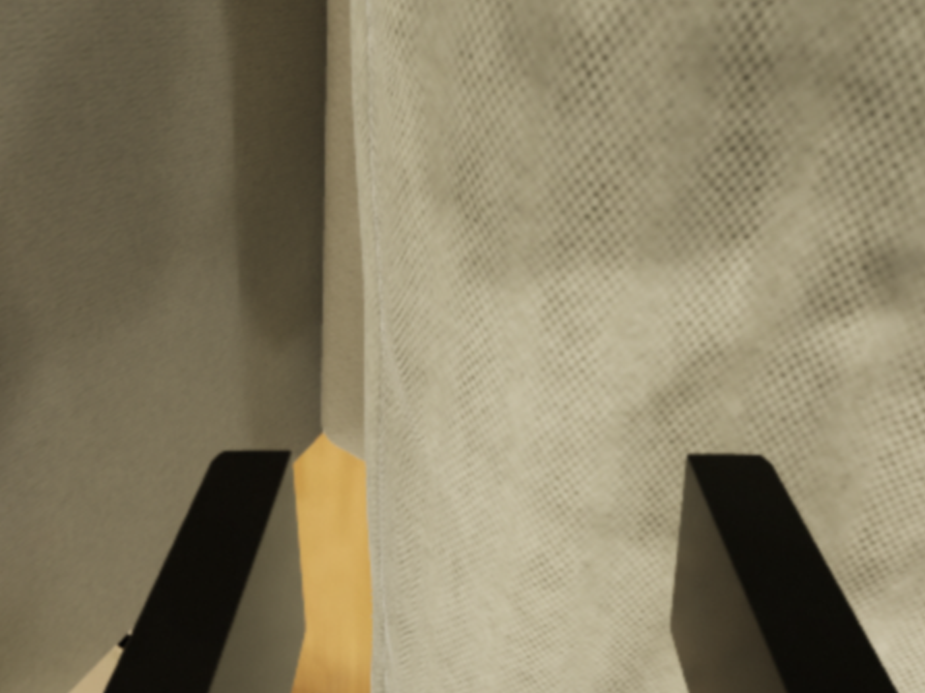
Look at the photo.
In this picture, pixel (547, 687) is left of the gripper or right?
right

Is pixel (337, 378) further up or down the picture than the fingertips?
up

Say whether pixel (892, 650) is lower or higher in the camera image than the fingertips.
lower

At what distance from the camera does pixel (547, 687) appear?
about 0.185 metres

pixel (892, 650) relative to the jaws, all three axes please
right 0.072 metres; down 0.063 metres; forward 0.051 metres

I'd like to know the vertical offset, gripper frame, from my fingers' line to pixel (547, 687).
down 0.087 metres

